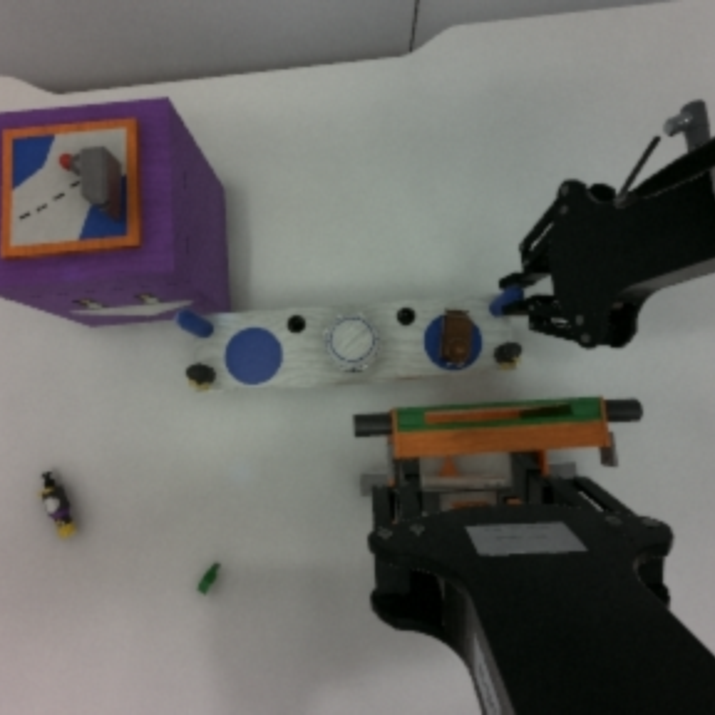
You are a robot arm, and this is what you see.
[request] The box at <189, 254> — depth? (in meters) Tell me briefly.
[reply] That's 0.282 m.
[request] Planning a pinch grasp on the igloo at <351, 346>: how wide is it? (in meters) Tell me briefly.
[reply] Maybe 0.037 m.
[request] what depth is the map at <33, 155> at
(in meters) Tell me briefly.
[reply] 0.260 m, roughly.
